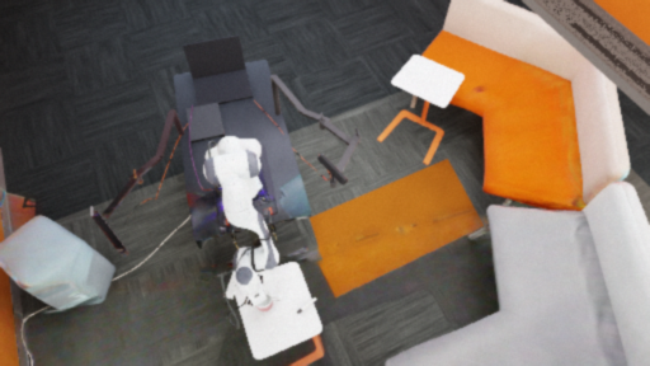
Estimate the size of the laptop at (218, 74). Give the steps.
Actual size ≈ 38.6 cm
Opposite edges: (210, 39), (225, 102)
Size in pixels = √((225 − 210)² + (102 − 39)²) = 65 px
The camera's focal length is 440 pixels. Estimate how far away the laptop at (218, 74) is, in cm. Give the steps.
Depth = focal length × actual size ÷ size in pixels = 440 × 38.6 ÷ 65 = 261.3 cm
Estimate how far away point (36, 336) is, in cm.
274.9
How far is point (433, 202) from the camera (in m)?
3.270
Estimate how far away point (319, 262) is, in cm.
301.9
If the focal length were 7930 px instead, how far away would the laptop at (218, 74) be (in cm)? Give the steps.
Depth = focal length × actual size ÷ size in pixels = 7930 × 38.6 ÷ 65 = 4709.2 cm
